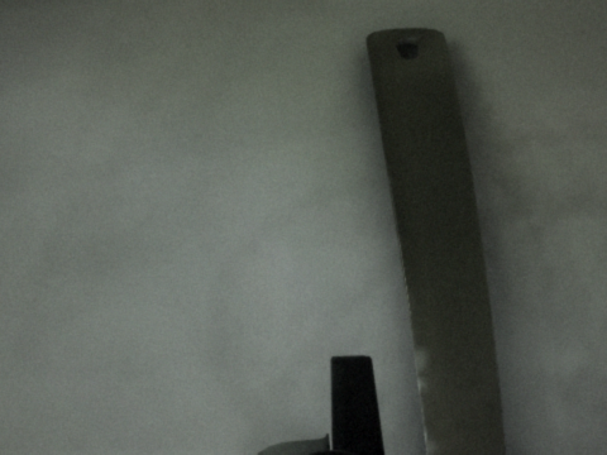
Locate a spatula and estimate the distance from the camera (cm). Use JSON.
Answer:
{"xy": [434, 269], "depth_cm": 20.4}

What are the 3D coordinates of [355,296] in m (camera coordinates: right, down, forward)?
(0.012, 0.016, 0.227)

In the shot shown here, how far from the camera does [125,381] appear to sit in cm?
21.2

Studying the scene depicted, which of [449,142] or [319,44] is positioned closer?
[449,142]

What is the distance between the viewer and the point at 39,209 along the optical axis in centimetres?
24.8

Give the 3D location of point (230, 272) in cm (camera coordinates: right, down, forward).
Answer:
(-1.8, 1.1, 23.3)

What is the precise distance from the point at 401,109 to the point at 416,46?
5.0cm

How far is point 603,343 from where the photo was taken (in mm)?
216

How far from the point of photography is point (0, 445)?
0.202 metres

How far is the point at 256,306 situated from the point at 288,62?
9.3cm

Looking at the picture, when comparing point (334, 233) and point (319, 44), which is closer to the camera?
point (334, 233)

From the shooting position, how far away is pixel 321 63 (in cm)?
28.7

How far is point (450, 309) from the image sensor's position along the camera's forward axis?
0.197 meters

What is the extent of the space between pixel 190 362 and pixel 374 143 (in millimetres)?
84

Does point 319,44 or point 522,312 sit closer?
point 522,312

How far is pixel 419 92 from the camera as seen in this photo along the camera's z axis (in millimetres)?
257

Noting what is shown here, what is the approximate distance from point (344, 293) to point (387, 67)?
0.075 m

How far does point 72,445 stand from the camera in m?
0.202
